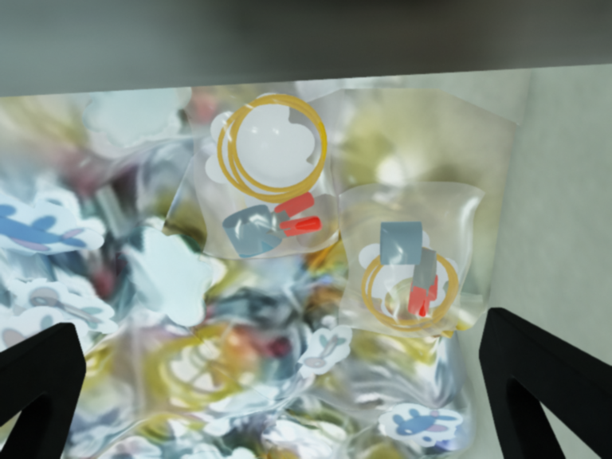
I want the one farther from the camera, the spot at pixel (38, 357) or the clear kit bag at (417, 294).
Answer:
the clear kit bag at (417, 294)
Which one's further back, the spot at pixel (281, 368) or the spot at pixel (559, 178)?
Answer:
the spot at pixel (281, 368)
Report the depth value at the spot at pixel (116, 92). In millimeters, please.
Answer:
181 mm
Between the spot at pixel (165, 194) and the spot at pixel (72, 170), what's closest to the camera?
Answer:
the spot at pixel (72, 170)
Does the spot at pixel (519, 429) fall at a range of less than 200 mm from the camera?
Answer:
yes
How far off is the spot at pixel (165, 194) from the clear kit bag at (417, 294), in millimeters?
Answer:
125 mm
Between the spot at pixel (72, 170) and the spot at pixel (281, 368), what's the distance, in millimeters?
Answer:
146 mm
